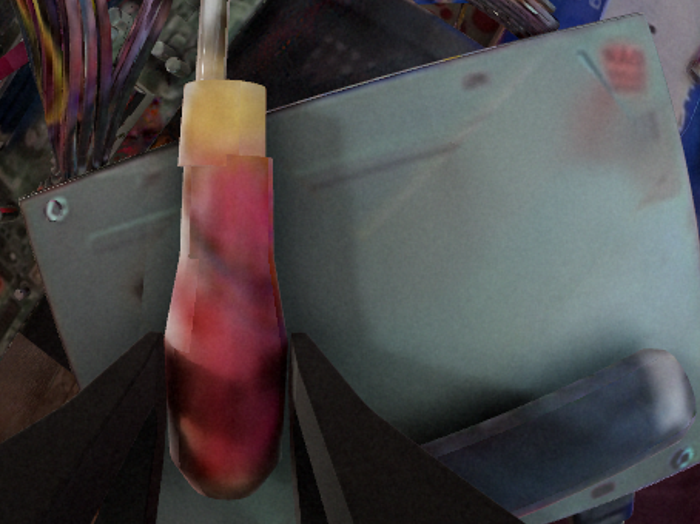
Relative to the camera, the dark grey bar located at column 568, row 433 sits at a depth of 9.6 centimetres.
Between point column 609, row 475 and the dark grey bar located at column 568, row 433, the distance is 1.5 centimetres.
For point column 378, row 432 versus point column 82, row 133, the deeper object is point column 82, row 133.
Relative to the camera, point column 450, row 455 sits at a depth of 10.1 centimetres.
The distance of point column 450, row 455 from point column 73, row 60 is about 10.0 centimetres.
Point column 686, row 285 and point column 73, row 60 differ in depth, and the closer of them is point column 73, row 60.
The camera sees point column 609, row 475 at a depth of 9.7 centimetres.
The segment joining point column 147, row 379 and point column 378, row 432 has a length of 4.0 centimetres.
